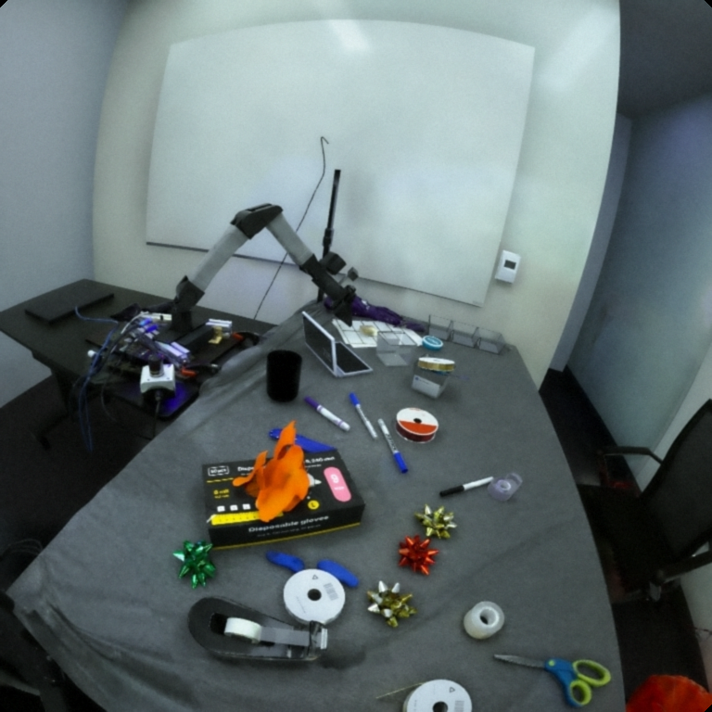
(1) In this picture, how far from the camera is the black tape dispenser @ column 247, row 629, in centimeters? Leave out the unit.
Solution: 28
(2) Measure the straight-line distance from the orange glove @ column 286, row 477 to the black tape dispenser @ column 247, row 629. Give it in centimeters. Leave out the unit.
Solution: 23
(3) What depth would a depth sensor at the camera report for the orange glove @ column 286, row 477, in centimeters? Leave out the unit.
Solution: 48
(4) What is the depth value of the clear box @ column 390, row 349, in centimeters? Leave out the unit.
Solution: 100
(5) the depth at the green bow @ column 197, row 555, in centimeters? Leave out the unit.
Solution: 39
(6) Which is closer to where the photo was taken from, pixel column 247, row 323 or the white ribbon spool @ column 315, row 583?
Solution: white ribbon spool @ column 315, row 583
